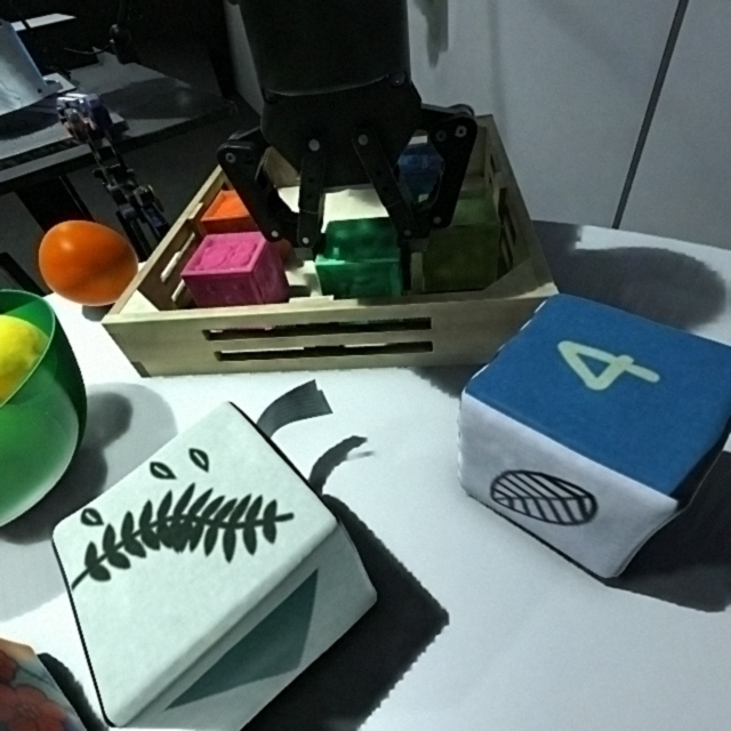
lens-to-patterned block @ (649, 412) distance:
14.6 centimeters
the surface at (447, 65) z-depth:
93.0 centimeters
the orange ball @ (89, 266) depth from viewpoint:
34.3 centimeters
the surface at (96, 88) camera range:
84.4 centimeters
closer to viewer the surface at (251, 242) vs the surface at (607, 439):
The surface at (607, 439)
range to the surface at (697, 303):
28.9 centimeters
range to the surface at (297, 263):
38.6 centimeters
